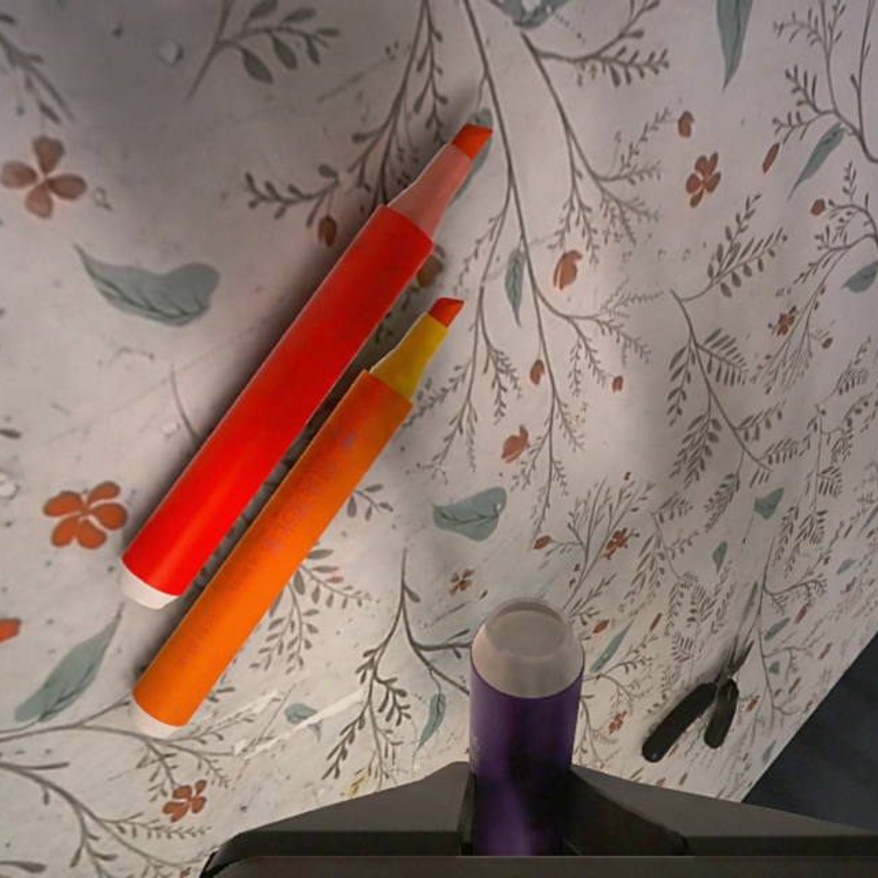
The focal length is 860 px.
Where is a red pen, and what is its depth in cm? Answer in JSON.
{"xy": [386, 270], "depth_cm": 17.9}
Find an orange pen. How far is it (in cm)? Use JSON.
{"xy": [387, 402], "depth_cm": 19.7}
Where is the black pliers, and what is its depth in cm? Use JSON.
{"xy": [720, 685], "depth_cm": 49.7}
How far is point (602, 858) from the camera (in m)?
0.07
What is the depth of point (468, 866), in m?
0.06
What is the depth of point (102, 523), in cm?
17.9
